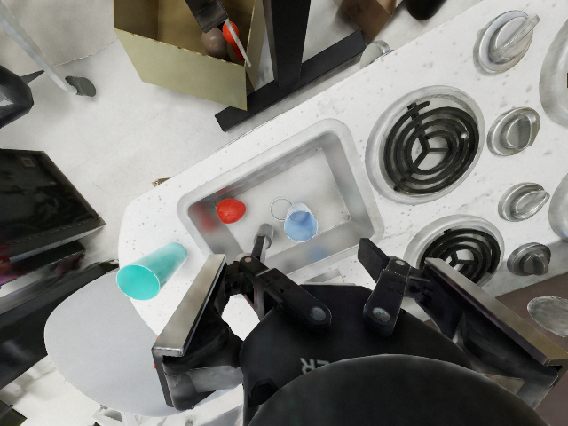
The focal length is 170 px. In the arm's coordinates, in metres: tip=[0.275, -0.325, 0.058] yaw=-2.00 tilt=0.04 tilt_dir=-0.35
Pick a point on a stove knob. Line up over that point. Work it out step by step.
Stove knob: at (515, 35)
Where the gripper would land: (299, 205)
Gap right in the picture ~ 0.191 m
Gap up in the picture ~ 0.192 m
Picture right, in the arm's axes = (cos(yaw), sin(yaw)) = (cos(-2.00), sin(-2.00)) = (-0.416, -0.909)
Picture up, in the arm's axes = (-sin(yaw), cos(yaw)) = (0.909, -0.416)
Move = gap right * picture right + gap up * picture up = 0.191 * (-0.416, -0.909) + 0.192 * (0.909, -0.416) = (0.095, -0.253) m
Target = tip + move = (0.275, -0.325) + (0.095, -0.253) = (0.370, -0.578) m
Length of the move = sqrt(0.095**2 + (-0.253)**2) = 0.270 m
Lined up before the move (within 0.02 m)? 0.270 >= 0.02, so no
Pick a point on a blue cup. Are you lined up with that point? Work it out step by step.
Blue cup: at (295, 221)
Where the gripper would land: (299, 205)
Gap right in the picture ~ -0.005 m
Gap up in the picture ~ -0.029 m
Picture right, in the arm's axes = (cos(yaw), sin(yaw)) = (cos(-2.00), sin(-2.00)) = (-0.416, -0.909)
Picture up, in the arm's axes = (-sin(yaw), cos(yaw)) = (0.909, -0.416)
Move = gap right * picture right + gap up * picture up = -0.005 * (-0.416, -0.909) + (-0.029) * (0.909, -0.416) = (-0.024, 0.017) m
Target = tip + move = (0.275, -0.325) + (-0.024, 0.017) = (0.251, -0.308) m
Length of the move = sqrt((-0.024)**2 + 0.017**2) = 0.029 m
Lined up (within 0.02 m)? 0.029 >= 0.02, so no
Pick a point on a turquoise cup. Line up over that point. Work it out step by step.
Turquoise cup: at (135, 273)
Where the gripper would land: (299, 205)
Gap right in the picture ~ -0.208 m
Gap up in the picture ~ -0.064 m
Picture right, in the arm's axes = (cos(yaw), sin(yaw)) = (cos(-2.00), sin(-2.00)) = (-0.416, -0.909)
Picture up, in the arm's axes = (-sin(yaw), cos(yaw)) = (0.909, -0.416)
Move = gap right * picture right + gap up * picture up = -0.208 * (-0.416, -0.909) + (-0.064) * (0.909, -0.416) = (0.028, 0.216) m
Target = tip + move = (0.275, -0.325) + (0.028, 0.216) = (0.303, -0.109) m
Length of the move = sqrt(0.028**2 + 0.216**2) = 0.218 m
Lined up before the move (within 0.02 m)? 0.218 >= 0.02, so no
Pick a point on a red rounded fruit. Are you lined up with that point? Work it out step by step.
Red rounded fruit: at (232, 208)
Where the gripper would land: (299, 205)
Gap right in the picture ~ -0.107 m
Gap up in the picture ~ 0.001 m
Picture right, in the arm's axes = (cos(yaw), sin(yaw)) = (cos(-2.00), sin(-2.00)) = (-0.416, -0.909)
Picture up, in the arm's axes = (-sin(yaw), cos(yaw)) = (0.909, -0.416)
Move = gap right * picture right + gap up * picture up = -0.107 * (-0.416, -0.909) + 0.001 * (0.909, -0.416) = (0.045, 0.097) m
Target = tip + move = (0.275, -0.325) + (0.045, 0.097) = (0.320, -0.228) m
Length of the move = sqrt(0.045**2 + 0.097**2) = 0.107 m
Lined up (within 0.02 m)? 0.107 >= 0.02, so no
